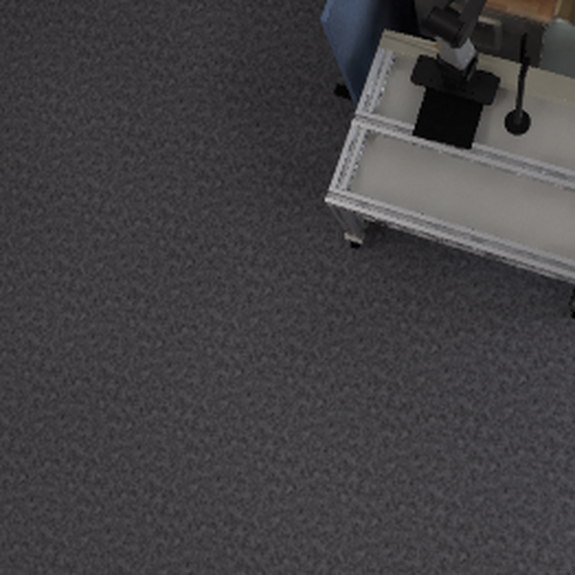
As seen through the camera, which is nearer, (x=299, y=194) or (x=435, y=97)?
(x=435, y=97)

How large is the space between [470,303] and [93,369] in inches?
42.85

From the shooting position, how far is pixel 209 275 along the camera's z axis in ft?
10.329

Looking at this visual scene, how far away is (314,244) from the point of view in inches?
122.29

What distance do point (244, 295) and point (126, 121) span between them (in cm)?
64.2

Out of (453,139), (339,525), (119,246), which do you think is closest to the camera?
(453,139)

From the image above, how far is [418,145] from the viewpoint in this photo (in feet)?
8.456

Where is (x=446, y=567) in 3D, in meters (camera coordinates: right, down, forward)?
(0.418, 0.735, 2.932)

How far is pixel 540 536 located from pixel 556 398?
1.181ft

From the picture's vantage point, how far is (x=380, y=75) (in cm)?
258.8

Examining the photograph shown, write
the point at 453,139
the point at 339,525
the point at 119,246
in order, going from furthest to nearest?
the point at 119,246, the point at 339,525, the point at 453,139

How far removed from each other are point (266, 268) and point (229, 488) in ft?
2.029

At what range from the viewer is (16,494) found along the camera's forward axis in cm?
316.4

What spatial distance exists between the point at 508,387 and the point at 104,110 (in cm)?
142.3

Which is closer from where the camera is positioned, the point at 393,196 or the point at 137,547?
the point at 393,196

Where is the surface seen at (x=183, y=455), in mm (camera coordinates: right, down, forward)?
(-292, 469, 3094)

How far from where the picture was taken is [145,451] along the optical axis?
3114 mm

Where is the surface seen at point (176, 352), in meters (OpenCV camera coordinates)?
(-0.316, 0.184, 3.136)

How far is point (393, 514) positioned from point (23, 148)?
5.021 feet

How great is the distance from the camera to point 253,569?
118.87 inches

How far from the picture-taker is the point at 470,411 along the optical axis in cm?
297.2

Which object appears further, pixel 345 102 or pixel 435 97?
pixel 345 102

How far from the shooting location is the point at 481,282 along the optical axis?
3011mm
